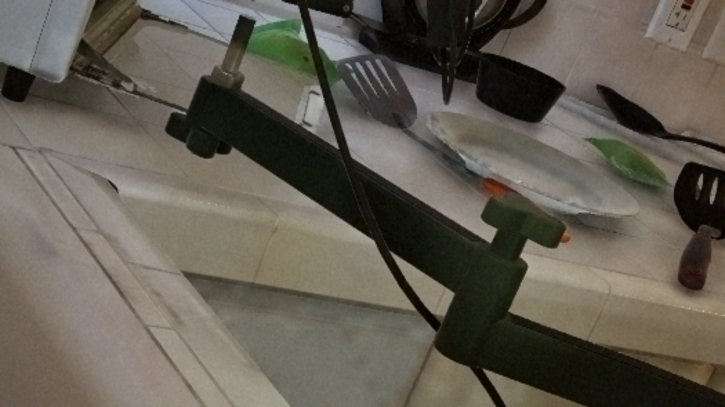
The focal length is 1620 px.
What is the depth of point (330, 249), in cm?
110.7
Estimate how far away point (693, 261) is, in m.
1.38
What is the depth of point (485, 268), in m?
0.70
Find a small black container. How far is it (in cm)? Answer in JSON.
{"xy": [532, 102], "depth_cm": 174.0}
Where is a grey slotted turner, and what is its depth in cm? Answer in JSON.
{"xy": [402, 112], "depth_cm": 148.4}
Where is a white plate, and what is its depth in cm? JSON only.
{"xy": [580, 191], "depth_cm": 150.1}
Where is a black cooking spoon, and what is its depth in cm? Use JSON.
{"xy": [637, 116], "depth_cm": 200.9}
